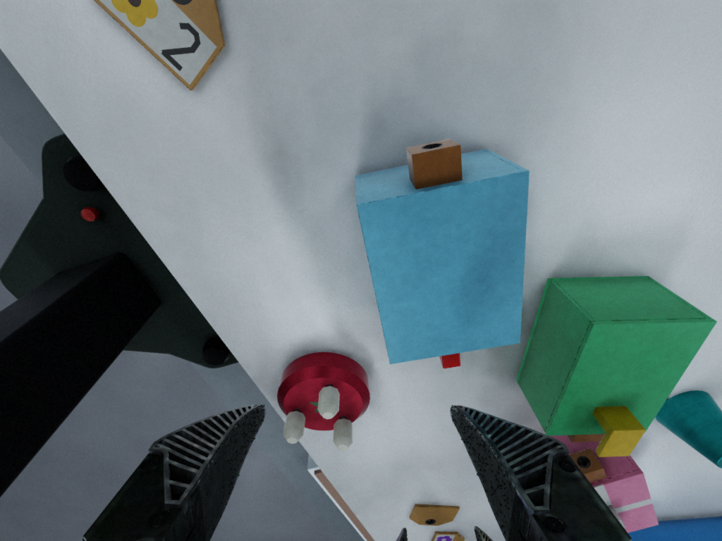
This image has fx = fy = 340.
I'm wondering how far the pin at column 328, row 403 is from the brown tag at column 442, row 515. Give it in cm. Tell me briefly. Around 28.9cm.
I'm wondering how far the green box at column 627, row 360 is from the blue box at column 460, row 228. Give it in cm. Tell me briefly. Around 15.0cm.
I'm wondering how far point column 335, row 220 is from point column 622, row 1. Give it in cm. Tell me briefly. Around 18.3cm.
